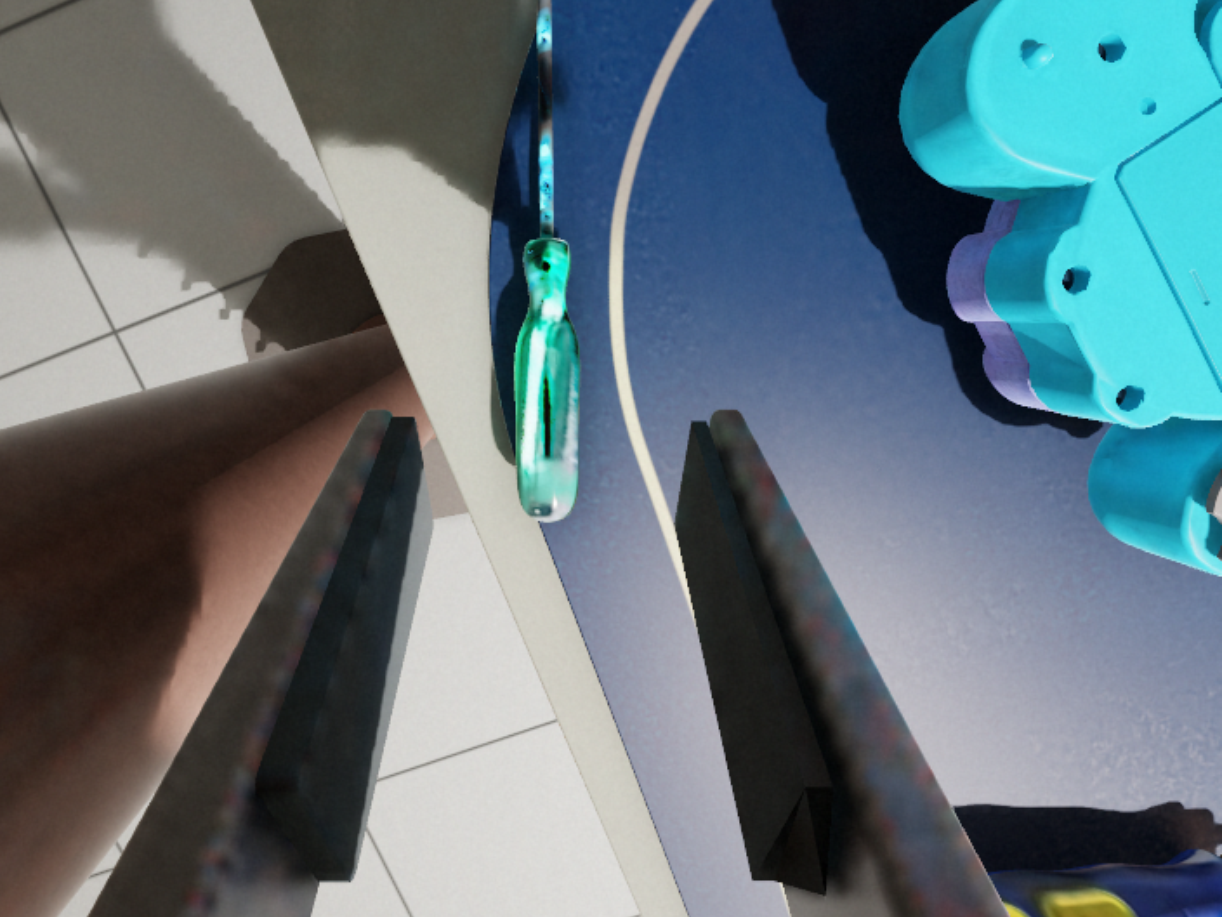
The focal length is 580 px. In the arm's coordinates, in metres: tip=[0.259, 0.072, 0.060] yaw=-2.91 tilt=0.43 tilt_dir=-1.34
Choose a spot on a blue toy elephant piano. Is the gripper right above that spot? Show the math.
Blue toy elephant piano: pixel (1113, 59)
Going straight down, the gripper lands at: (553, 401)
Error right in the image: about 0.094 m
Error up in the image: about 0.062 m
Image right, in the arm's axes = (cos(yaw), sin(yaw)) = (cos(-2.91), sin(-2.91)) = (-0.973, -0.230)
Image up, in the arm's axes = (-sin(yaw), cos(yaw)) = (0.230, -0.973)
Move = error right * image right + error up * image up = 0.094 * (-0.973, -0.230) + 0.062 * (0.230, -0.973) = (-0.077, -0.082) m
Goal = tip + move = (0.259, 0.072) + (-0.077, -0.082) = (0.182, -0.010) m
Distance to move = sqrt((-0.077)^2 + (-0.082)^2) = 0.112 m
Lined up (within 0.02 m)? 0.112 >= 0.02, so no
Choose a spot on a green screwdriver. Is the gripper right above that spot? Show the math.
Green screwdriver: pixel (545, 325)
Going straight down, the gripper lands at: (553, 401)
Error right in the image: about -0.001 m
Error up in the image: about 0.017 m
Image right, in the arm's axes = (cos(yaw), sin(yaw)) = (cos(-2.91), sin(-2.91)) = (-0.973, -0.230)
Image up, in the arm's axes = (-sin(yaw), cos(yaw)) = (0.230, -0.973)
Move = error right * image right + error up * image up = -0.001 * (-0.973, -0.230) + 0.017 * (0.230, -0.973) = (0.005, -0.016) m
Goal = tip + move = (0.259, 0.072) + (0.005, -0.016) = (0.264, 0.056) m
Distance to move = sqrt(0.005^2 + (-0.016)^2) = 0.017 m
Lined up (within 0.02 m)? 0.017 < 0.02, so yes
